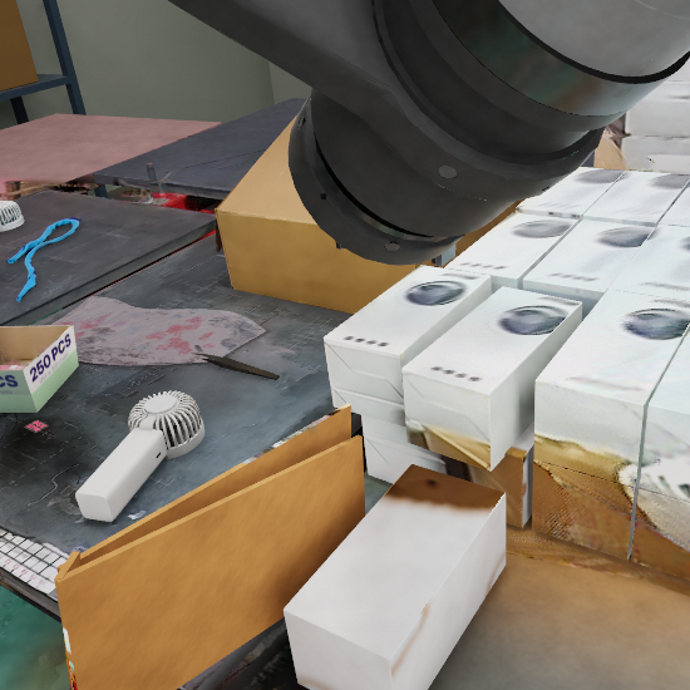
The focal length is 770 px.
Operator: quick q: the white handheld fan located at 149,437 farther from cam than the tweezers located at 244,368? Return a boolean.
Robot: False
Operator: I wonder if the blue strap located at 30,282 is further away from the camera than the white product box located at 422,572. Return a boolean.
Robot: True
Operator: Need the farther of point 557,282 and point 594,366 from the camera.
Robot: I'd go with point 557,282.
